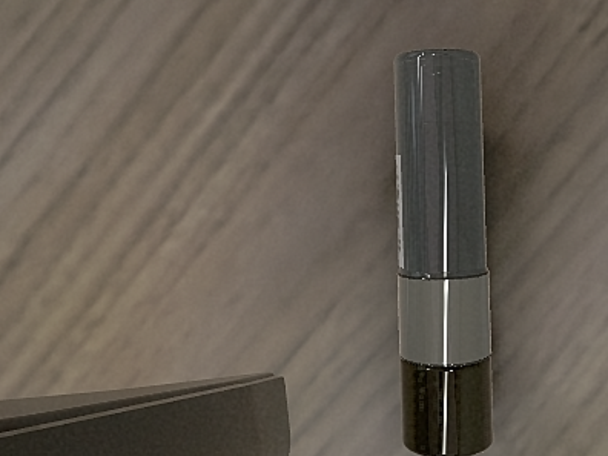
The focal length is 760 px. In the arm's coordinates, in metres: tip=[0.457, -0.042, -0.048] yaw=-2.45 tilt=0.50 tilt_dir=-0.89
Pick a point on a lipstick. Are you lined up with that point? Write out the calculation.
Lipstick: at (461, 419)
Spot straight below the gripper: (452, 325)
Error right in the image ≈ 0.002 m
Error up in the image ≈ -0.018 m
Image right, in the arm's axes = (cos(yaw), sin(yaw)) = (cos(-2.45), sin(-2.45)) = (-0.770, -0.638)
Image up, in the arm's axes = (-sin(yaw), cos(yaw)) = (0.638, -0.770)
Move = error right * image right + error up * image up = 0.002 * (-0.770, -0.638) + (-0.018) * (0.638, -0.770) = (-0.013, 0.013) m
Goal = tip + move = (0.457, -0.042) + (-0.013, 0.013) = (0.444, -0.029) m
Distance to move = sqrt((-0.013)^2 + 0.013^2) = 0.018 m
Lined up (within 0.02 m)? 0.018 < 0.02, so yes
